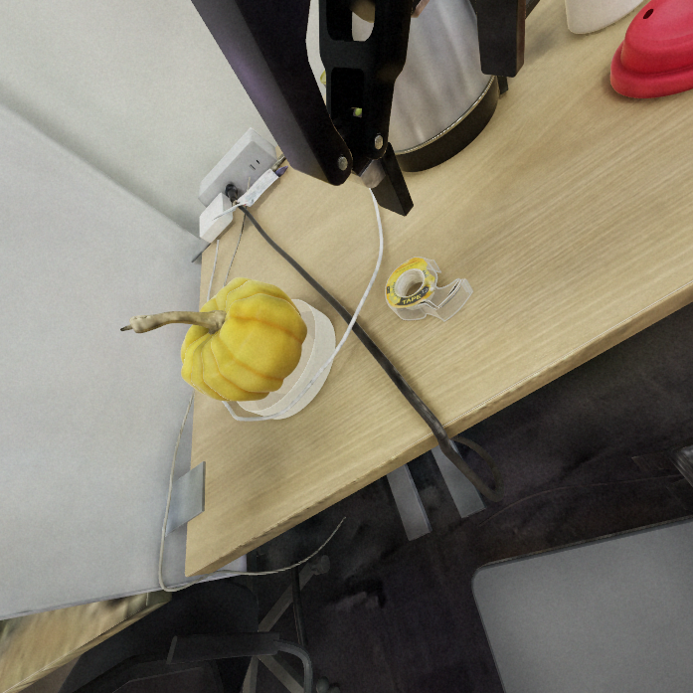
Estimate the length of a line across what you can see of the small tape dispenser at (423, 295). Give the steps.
Actual size ~ 5.6 cm
Edge pixels: (409, 320), (440, 269)
Size in pixels = sqrt((440 - 409)**2 + (320 - 269)**2) = 60 px
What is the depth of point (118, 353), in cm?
42.4
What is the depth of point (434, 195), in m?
0.324
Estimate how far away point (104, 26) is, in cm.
53.9
